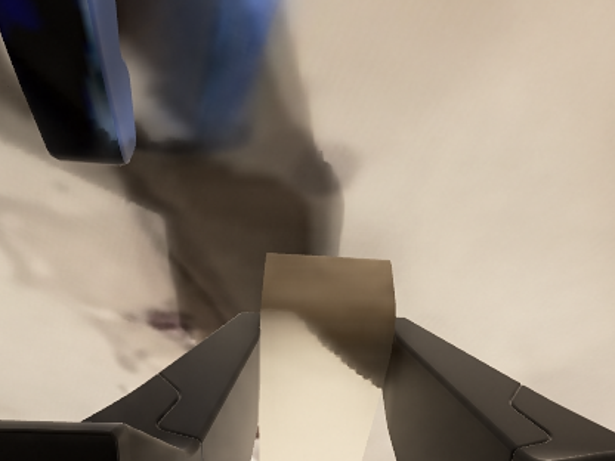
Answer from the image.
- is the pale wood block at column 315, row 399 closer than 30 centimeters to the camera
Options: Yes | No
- Yes
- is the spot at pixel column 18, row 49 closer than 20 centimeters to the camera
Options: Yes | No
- Yes
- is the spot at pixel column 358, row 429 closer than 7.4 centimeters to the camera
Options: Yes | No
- No
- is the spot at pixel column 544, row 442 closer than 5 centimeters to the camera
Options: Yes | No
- No
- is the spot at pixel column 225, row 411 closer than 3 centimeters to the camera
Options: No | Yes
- No
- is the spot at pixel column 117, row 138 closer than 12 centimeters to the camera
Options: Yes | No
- Yes
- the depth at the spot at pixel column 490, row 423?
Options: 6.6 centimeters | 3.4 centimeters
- 6.6 centimeters
